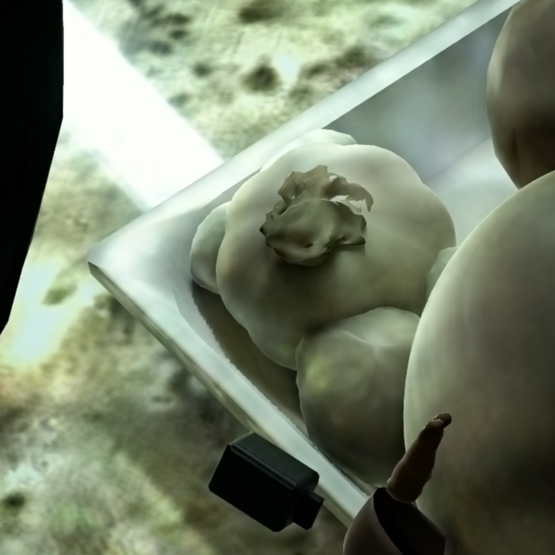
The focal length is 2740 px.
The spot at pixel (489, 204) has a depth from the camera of 55.7 centimeters.
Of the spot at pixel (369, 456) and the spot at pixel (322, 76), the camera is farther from the spot at pixel (322, 76).
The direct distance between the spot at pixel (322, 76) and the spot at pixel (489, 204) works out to 6.1 centimeters.
